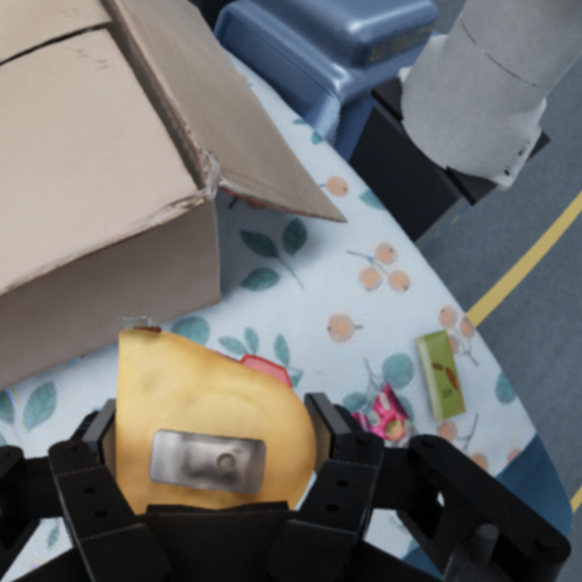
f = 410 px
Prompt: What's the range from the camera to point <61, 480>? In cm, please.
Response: roughly 7.1 centimeters

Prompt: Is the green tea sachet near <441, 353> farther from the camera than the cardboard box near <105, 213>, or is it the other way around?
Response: the green tea sachet

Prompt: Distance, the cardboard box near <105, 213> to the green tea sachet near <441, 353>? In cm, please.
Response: roughly 29.9 centimeters

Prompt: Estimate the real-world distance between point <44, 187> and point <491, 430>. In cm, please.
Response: roughly 40.0 centimeters

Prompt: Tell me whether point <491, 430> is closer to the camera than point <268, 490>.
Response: no

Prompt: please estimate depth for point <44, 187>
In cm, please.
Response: roughly 16.3 centimeters

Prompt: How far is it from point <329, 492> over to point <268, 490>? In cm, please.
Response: roughly 4.9 centimeters

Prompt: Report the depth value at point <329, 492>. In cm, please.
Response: roughly 7.6 centimeters

